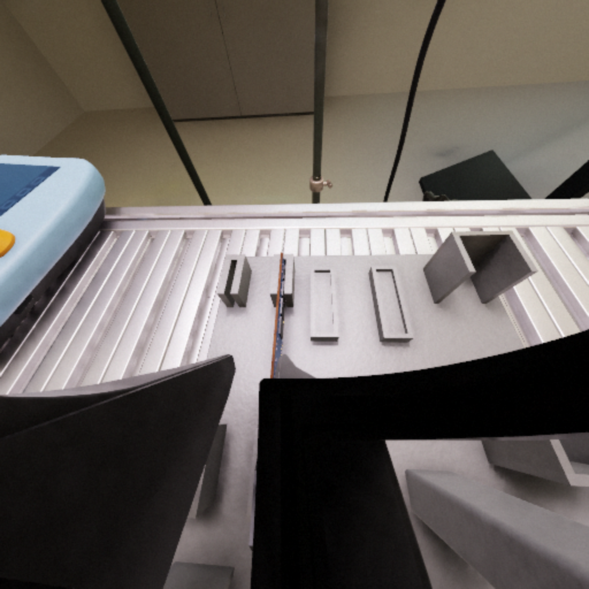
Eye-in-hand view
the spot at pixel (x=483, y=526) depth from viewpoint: 60 millimetres
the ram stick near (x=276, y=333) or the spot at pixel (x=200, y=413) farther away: The ram stick near (x=276, y=333)
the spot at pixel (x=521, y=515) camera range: 60 millimetres
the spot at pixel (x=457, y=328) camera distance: 146 millimetres
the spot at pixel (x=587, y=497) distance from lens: 102 millimetres
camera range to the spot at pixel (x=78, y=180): 199 millimetres
